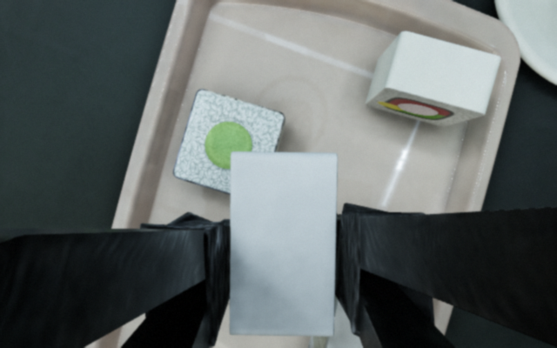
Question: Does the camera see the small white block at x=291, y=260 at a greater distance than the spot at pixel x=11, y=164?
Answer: No

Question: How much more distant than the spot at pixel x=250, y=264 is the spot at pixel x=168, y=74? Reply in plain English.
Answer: The spot at pixel x=168, y=74 is 8.6 cm farther back.

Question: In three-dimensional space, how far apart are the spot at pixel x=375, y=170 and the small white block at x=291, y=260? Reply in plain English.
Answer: 10.5 cm

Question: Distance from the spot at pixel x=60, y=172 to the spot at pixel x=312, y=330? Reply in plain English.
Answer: Straight line: 15.1 cm.

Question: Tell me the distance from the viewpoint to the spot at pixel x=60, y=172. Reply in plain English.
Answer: Approximately 17.4 cm.

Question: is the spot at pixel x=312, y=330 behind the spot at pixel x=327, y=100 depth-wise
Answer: No

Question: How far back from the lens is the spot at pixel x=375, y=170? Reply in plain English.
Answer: Estimated at 16.9 cm.

